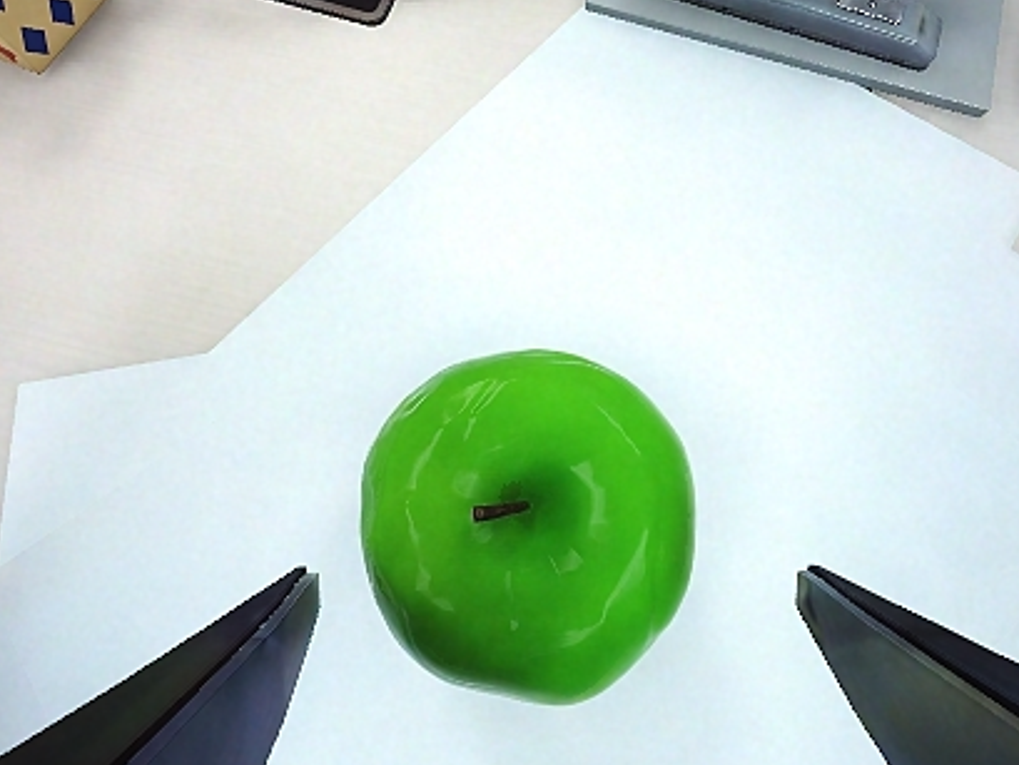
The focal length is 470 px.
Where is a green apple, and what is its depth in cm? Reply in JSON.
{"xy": [586, 551], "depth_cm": 8.8}
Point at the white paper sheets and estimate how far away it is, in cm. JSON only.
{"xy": [53, 437], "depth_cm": 16.5}
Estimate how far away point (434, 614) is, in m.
0.087
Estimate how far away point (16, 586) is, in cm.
15.1
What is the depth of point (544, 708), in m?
0.141
